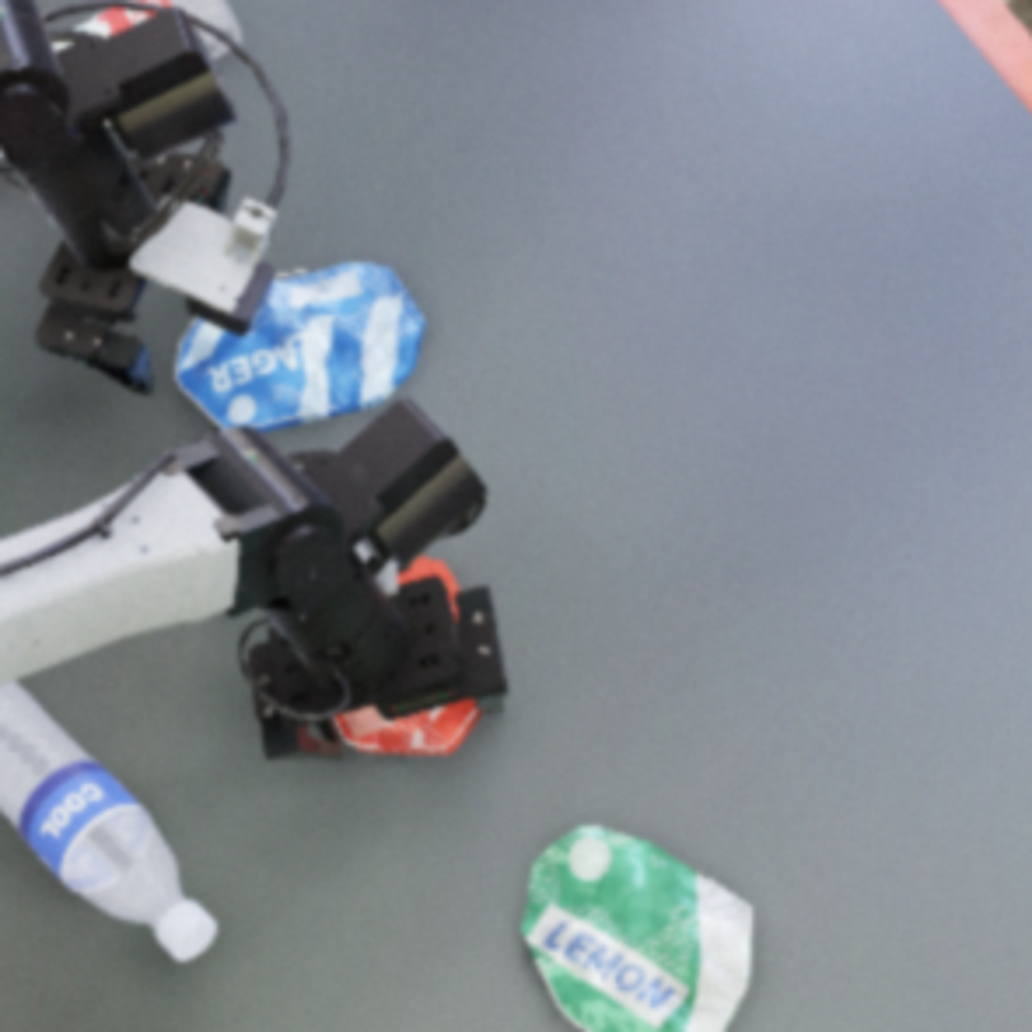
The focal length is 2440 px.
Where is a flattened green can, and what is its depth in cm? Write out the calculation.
Pixel: (613, 970)
Opposite edges: (532, 878), (734, 1013)
Apparent size = sqrt((734 - 532)**2 + (1013 - 878)**2) = 243 px
Real size ~ 13.8 cm
Depth = focal length * real size / apparent size = 2440 * 13.8 / 243 = 138.6 cm
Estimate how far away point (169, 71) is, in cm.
133.8
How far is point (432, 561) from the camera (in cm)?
143.7
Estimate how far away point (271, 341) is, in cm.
152.8
